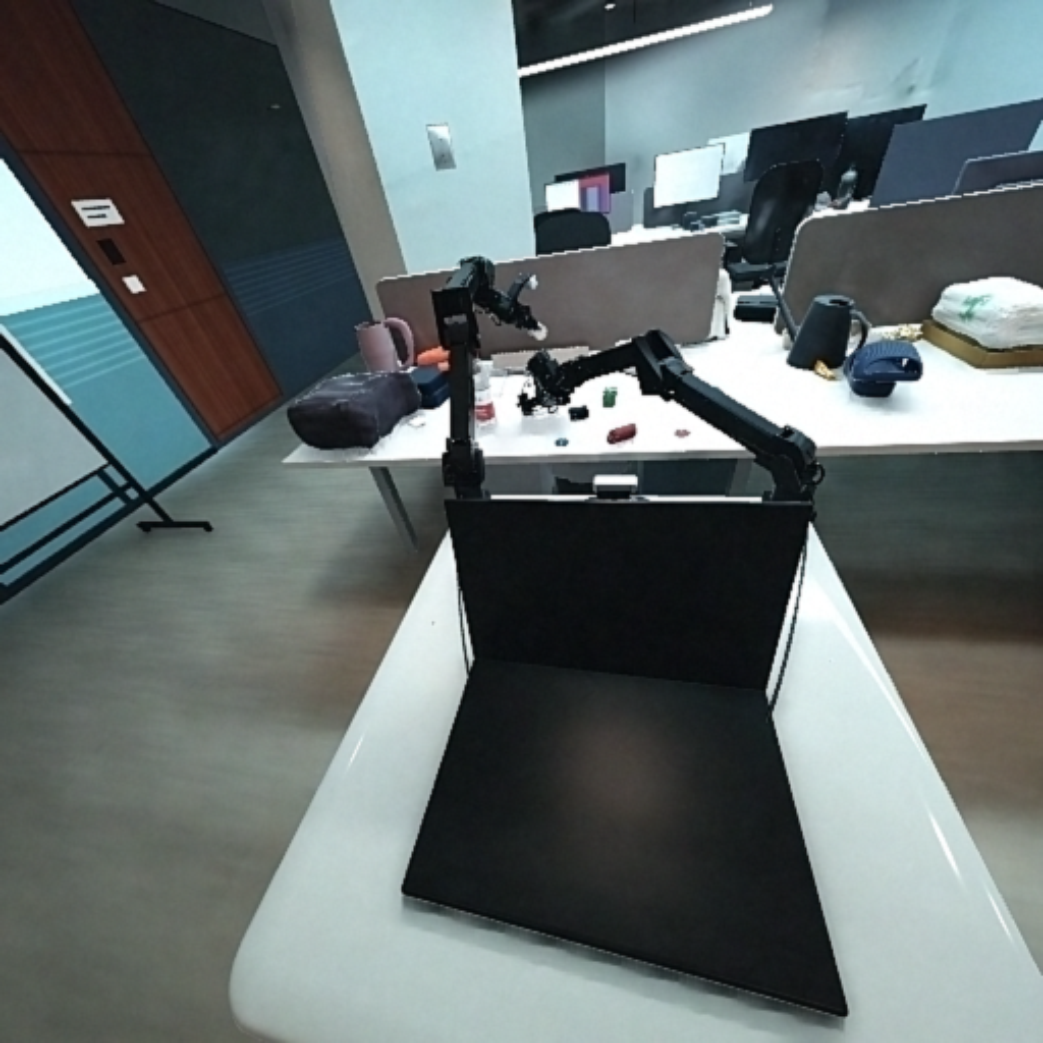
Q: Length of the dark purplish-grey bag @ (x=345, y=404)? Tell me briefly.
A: About 382 mm, I think.
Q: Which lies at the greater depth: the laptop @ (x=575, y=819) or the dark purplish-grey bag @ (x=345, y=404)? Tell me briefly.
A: That's the dark purplish-grey bag.
